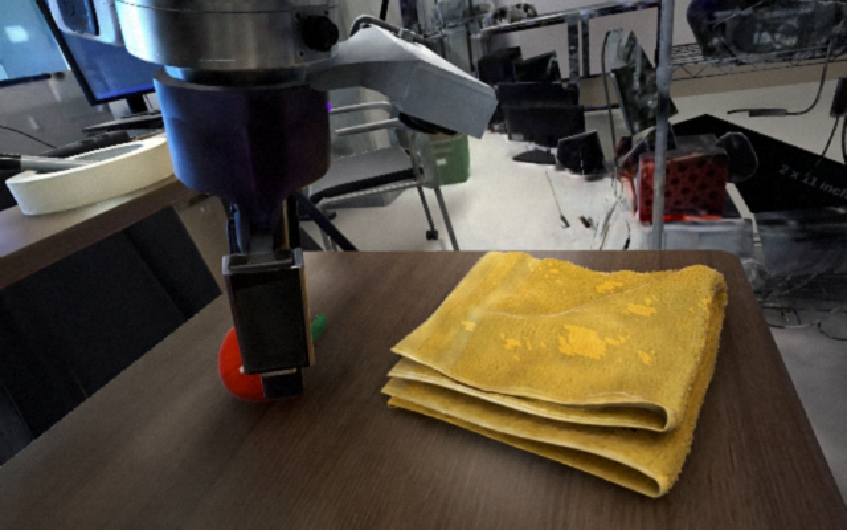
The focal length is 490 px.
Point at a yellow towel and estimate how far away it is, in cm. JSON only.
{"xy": [502, 351], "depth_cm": 29.6}
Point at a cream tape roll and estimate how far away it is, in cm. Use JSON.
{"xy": [27, 187], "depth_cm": 33.3}
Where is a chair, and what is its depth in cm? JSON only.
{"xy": [324, 190], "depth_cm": 166.0}
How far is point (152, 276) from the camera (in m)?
1.271
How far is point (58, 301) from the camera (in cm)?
105.3
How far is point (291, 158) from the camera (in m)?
0.214
